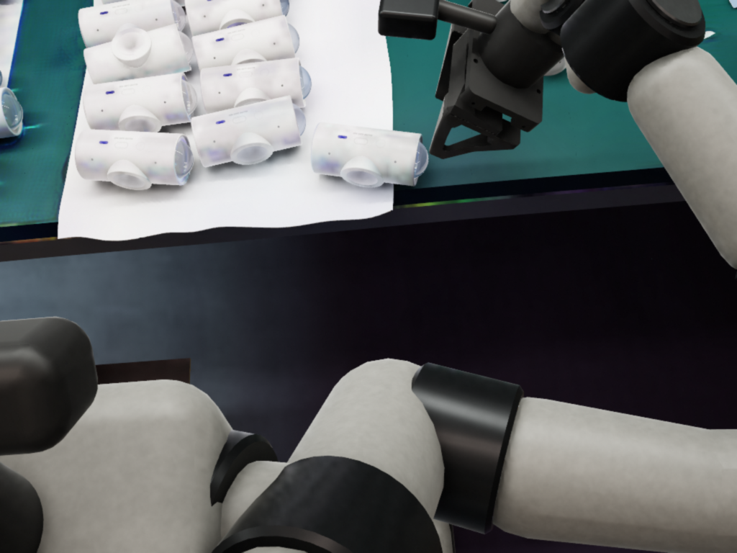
Point [318, 483] from the white cylindrical fitting located at [370, 163], distance in cm? No need to be exact.
~42 cm.
Estimate depth: the white cylindrical fitting located at [370, 163]. (Unit: cm) No need to be exact.
~73 cm.
What distance separates point [59, 297] from the camera in cm? No need to be exact.
~160 cm.
Please report the distance between the lens and point [317, 199]. (Unit: cm) No need to be exact.
~77 cm.
What's the distance from my viewpoint to point [685, 489] in cm? No need to be exact.
~42 cm.
Can you tell me whether point [507, 440] or point [208, 98] is closer to the camera?
Point [507, 440].
Point [318, 483] vs point [77, 214], which is nearer the lens?
Point [318, 483].
